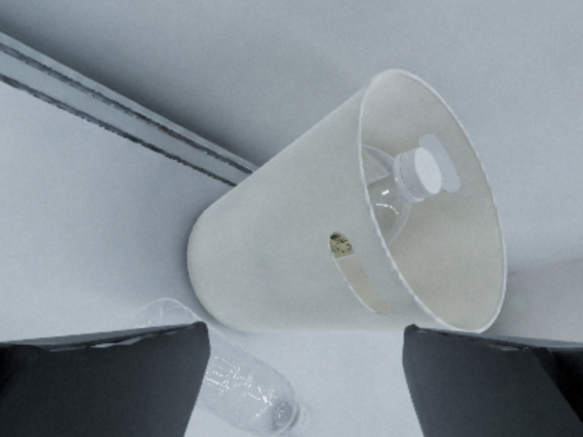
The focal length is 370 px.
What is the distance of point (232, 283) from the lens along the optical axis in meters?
0.32

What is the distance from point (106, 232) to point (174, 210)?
0.07 m

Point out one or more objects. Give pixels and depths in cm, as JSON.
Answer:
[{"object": "white bin", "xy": [262, 258], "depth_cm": 28.0}]

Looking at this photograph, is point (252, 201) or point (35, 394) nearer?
point (35, 394)

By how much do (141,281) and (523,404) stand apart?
35.1cm

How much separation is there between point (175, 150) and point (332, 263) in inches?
11.01

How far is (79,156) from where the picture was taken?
351mm

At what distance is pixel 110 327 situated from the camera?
1.072 feet

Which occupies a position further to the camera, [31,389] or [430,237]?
[430,237]

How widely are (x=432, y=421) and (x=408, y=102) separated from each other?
0.28 metres

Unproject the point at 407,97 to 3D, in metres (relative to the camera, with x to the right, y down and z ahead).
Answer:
(0.096, -0.099, 0.304)

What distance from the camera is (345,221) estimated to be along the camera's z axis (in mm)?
211

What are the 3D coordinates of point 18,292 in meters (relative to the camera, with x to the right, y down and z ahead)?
(-0.208, 0.058, 0.294)

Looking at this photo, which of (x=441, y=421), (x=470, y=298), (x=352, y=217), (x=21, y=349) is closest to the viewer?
(x=21, y=349)

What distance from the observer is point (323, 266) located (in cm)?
23.5

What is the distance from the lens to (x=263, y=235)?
0.28 m

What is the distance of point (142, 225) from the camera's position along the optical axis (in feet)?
1.21

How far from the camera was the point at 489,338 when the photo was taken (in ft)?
0.21
